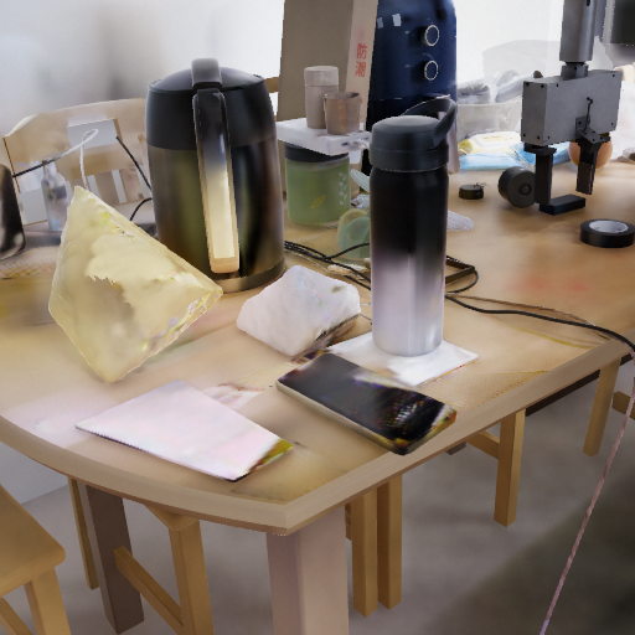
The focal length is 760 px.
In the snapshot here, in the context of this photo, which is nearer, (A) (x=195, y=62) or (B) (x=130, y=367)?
(B) (x=130, y=367)

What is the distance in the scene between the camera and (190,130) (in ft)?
2.665

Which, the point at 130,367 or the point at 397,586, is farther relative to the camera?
the point at 397,586

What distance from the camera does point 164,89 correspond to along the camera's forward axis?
81.5 centimetres

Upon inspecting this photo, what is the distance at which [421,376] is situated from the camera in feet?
2.289

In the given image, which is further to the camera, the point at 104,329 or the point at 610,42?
the point at 610,42

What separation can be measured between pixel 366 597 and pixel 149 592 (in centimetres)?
39.5

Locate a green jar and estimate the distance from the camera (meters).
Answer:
(306, 206), 1.084 meters

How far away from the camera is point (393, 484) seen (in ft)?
4.262

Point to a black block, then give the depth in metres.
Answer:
(553, 210), 1.103 metres

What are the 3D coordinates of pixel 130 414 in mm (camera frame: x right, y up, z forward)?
(-160, -84, 653)

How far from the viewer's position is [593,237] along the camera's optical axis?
982mm

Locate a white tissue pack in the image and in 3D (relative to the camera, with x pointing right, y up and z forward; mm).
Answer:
(290, 299), at (-26, 18, 747)

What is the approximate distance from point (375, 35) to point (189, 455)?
0.807m

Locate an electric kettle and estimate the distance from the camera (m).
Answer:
(199, 192), 0.838 m

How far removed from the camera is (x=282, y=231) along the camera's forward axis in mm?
921

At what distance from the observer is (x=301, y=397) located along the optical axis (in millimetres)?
661

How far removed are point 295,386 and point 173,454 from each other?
0.429 feet

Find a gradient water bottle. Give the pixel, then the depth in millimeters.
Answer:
(413, 320), 709 millimeters

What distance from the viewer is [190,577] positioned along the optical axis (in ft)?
3.503

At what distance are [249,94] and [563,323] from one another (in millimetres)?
409

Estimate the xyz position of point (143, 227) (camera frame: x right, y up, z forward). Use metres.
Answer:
(-0.247, 0.127, 1.077)

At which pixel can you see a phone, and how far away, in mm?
[390, 401], 643 mm
